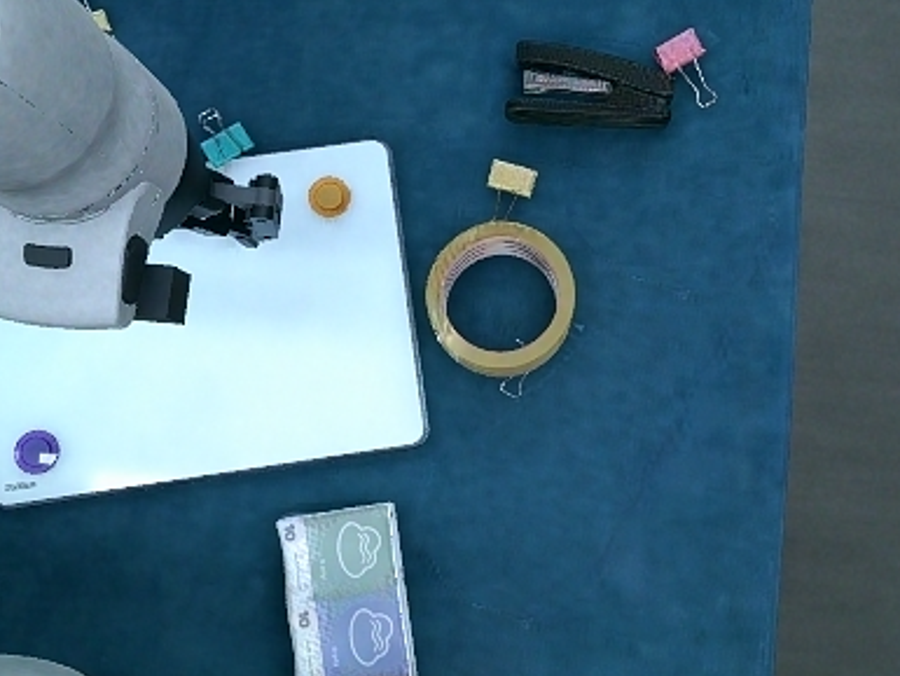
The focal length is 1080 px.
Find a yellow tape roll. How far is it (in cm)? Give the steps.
Position in the image: (492, 242)
Endpoints: (500, 222), (500, 376)
Apparent span = 376 - 222 = 154 px
Physical span ≈ 10.3 cm
Distance = focal length * physical span / apparent span = 1080 * 10.3 / 154 = 72.2 cm
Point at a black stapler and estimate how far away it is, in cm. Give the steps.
Position in the image: (639, 108)
Endpoints: (524, 81), (670, 102)
Apparent span = sqrt((670 - 524)^2 + (102 - 81)^2) = 148 px
Physical span ≈ 10.7 cm
Distance = focal length * physical span / apparent span = 1080 * 10.7 / 148 = 78.1 cm
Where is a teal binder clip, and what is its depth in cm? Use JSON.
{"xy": [230, 150], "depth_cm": 76.7}
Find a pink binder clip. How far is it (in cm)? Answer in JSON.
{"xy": [669, 50], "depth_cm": 78.8}
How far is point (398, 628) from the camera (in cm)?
68.7
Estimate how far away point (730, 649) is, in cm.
73.6
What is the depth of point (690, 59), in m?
0.791
